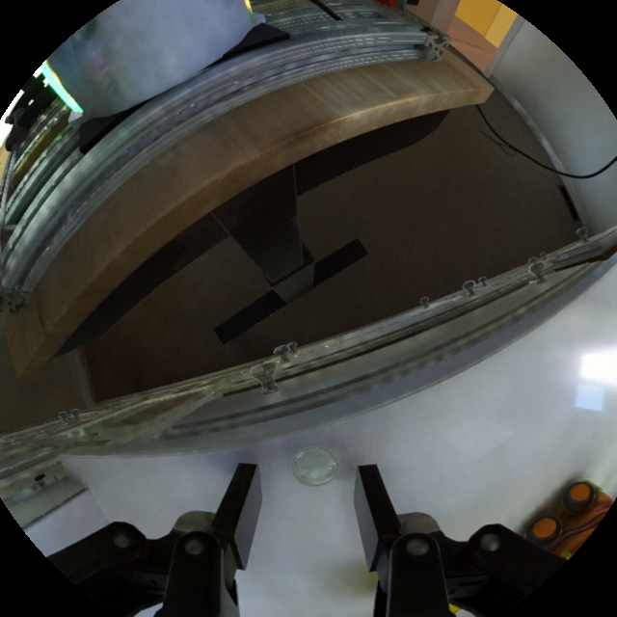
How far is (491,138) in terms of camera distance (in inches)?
41.29

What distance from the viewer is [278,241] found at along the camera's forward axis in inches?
11.92

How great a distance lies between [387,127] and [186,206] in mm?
192

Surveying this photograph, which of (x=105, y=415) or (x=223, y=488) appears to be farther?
(x=105, y=415)

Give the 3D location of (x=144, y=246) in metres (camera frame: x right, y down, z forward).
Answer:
(-0.112, -0.043, 0.141)

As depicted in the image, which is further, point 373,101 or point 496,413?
point 373,101

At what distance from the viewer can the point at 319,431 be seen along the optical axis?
9.2 cm

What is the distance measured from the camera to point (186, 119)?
0.12m

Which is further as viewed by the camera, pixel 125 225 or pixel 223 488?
pixel 125 225

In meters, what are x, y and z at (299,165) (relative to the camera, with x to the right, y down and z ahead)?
(-0.008, -0.119, 0.184)

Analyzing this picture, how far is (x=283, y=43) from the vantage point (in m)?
0.10

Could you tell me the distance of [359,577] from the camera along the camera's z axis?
0.08 metres

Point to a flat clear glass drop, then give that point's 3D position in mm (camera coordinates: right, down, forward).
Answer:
(307, 468), at (-1, 62, 84)

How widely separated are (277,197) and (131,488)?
0.24 m

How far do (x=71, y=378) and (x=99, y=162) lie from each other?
135.1 cm

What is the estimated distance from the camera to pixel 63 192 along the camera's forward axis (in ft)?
0.31

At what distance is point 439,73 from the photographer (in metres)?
0.14

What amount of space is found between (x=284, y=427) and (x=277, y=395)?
13.7cm
